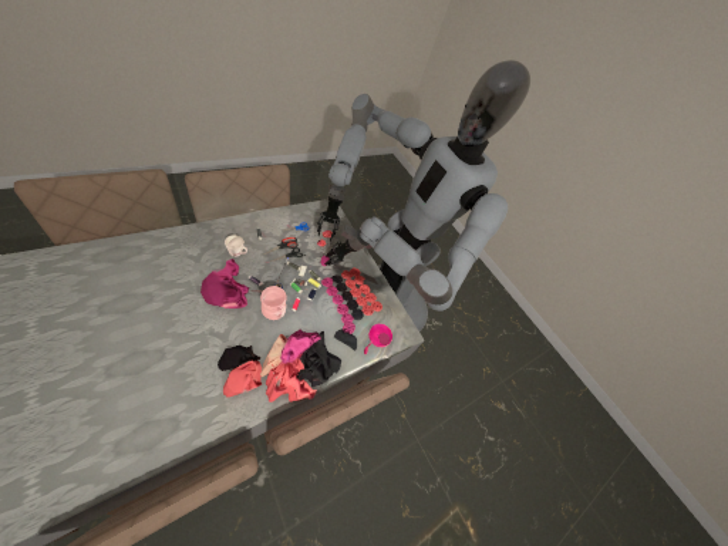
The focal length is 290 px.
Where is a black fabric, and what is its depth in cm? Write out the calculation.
Pixel: (327, 364)
Edges: (305, 351), (332, 374)
Size in the image = √((332 - 305)² + (374 - 351)²) = 35 px
Physical size ≈ 12.8 cm
Distance = focal length × physical size / size in the image = 290 × 12.8 / 35 = 106.1 cm
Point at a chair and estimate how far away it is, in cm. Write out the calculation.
Pixel: (249, 195)
Edges: (190, 198), (289, 179)
Size in the image = √((289 - 190)² + (198 - 179)²) = 101 px
Physical size ≈ 43.9 cm
Distance = focal length × physical size / size in the image = 290 × 43.9 / 101 = 126.0 cm
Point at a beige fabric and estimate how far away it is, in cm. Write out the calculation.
Pixel: (280, 340)
Edges: (266, 375), (285, 337)
Size in the image = √((285 - 266)² + (375 - 337)²) = 42 px
Physical size ≈ 14.5 cm
Distance = focal length × physical size / size in the image = 290 × 14.5 / 42 = 100.1 cm
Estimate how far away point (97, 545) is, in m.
0.583
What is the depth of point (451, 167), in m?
1.017
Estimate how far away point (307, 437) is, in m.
0.785
